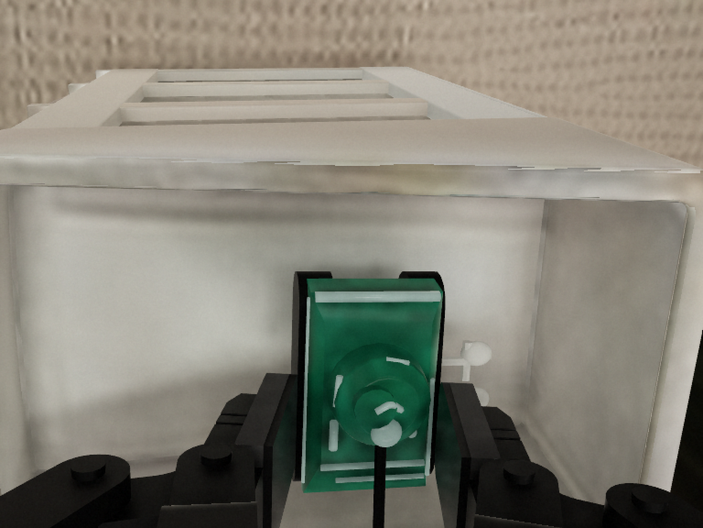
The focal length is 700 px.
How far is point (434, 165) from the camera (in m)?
0.130
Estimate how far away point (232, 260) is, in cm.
17.7
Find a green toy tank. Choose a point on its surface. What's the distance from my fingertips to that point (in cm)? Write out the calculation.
Where the fingertips would meet: at (366, 431), depth ≈ 15.0 cm
Green toy tank: at (343, 356), depth ≈ 14.7 cm
Ahead = object depth - fingertip depth = 14.7 - 15.0 = -0.3 cm
Right of the fingertips ≈ -0.5 cm
Down from the fingertips ≈ -1.7 cm
Total distance = √(ahead² + right² + down²) = √((-0.3)² + (-0.5)² + (-1.7)²) = 1.8 cm
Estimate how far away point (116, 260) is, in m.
0.172
